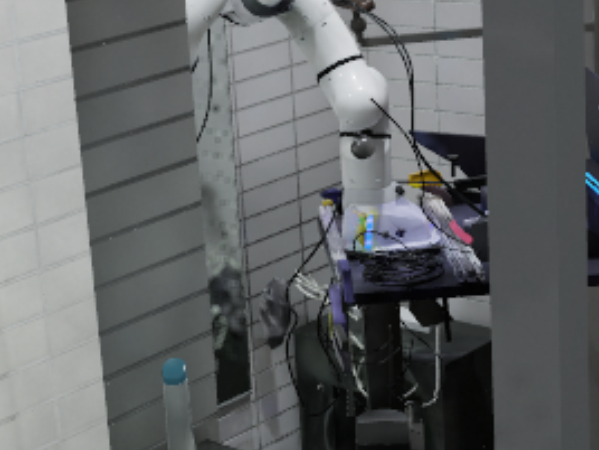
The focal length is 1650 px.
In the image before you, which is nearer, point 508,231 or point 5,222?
point 508,231

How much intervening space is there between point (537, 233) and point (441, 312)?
228.4 cm

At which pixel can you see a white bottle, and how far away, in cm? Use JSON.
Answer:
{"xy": [179, 410], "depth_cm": 250.0}

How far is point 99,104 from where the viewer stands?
2.471 m

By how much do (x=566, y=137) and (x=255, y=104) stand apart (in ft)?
8.548

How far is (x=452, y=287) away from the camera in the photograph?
3464mm

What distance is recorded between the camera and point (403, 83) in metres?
4.535

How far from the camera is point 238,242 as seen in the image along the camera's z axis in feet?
14.423

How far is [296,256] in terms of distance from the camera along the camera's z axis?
15.113 ft

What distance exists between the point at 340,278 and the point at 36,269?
3.084 ft

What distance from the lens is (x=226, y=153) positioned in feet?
14.144

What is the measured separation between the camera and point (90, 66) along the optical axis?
244.6cm

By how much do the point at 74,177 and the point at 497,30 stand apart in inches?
40.55

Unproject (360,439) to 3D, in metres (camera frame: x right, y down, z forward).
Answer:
(0.086, 0.301, 2.326)

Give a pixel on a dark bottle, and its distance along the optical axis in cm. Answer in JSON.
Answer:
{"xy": [378, 444], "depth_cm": 232.2}

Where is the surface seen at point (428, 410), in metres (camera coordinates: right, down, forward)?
(0.336, 0.487, 4.369)

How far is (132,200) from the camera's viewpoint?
255.5 centimetres
